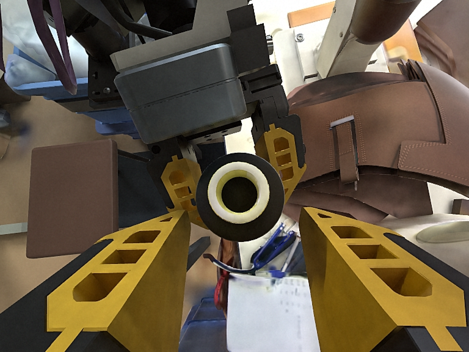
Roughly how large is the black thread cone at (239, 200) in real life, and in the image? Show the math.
Real size ≈ 3.6 cm
Endpoints: (239, 152), (239, 241)
Size in pixels = 241 - 152 = 89 px
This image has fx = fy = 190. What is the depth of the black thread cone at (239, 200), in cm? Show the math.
Distance from the camera = focal length × real size / size in pixels = 190 × 3.6 / 89 = 7.7 cm
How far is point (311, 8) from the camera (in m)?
0.36
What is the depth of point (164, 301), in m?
0.06
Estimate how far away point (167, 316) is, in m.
0.07
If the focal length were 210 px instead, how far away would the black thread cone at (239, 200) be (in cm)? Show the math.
Distance from the camera = focal length × real size / size in pixels = 210 × 3.6 / 89 = 8.5 cm
